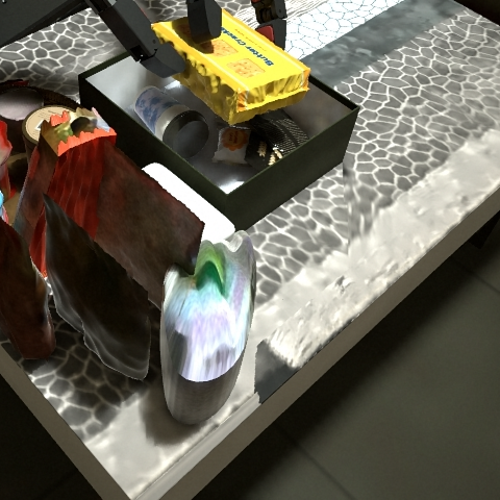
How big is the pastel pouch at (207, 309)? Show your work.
Physical size ≈ 22.9 cm
Edge pixels: (201, 421), (212, 241)
Size in pixels = √((212 − 201)² + (421 − 241)²) = 180 px
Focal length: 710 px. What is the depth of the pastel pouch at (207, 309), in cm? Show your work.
Depth = focal length × physical size / size in pixels = 710 × 22.9 / 180 = 90.3 cm
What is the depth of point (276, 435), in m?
1.34
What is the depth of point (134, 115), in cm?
123.7
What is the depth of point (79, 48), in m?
1.35
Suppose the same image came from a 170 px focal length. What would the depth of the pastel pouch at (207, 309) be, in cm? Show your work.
Depth = focal length × physical size / size in pixels = 170 × 22.9 / 180 = 21.6 cm
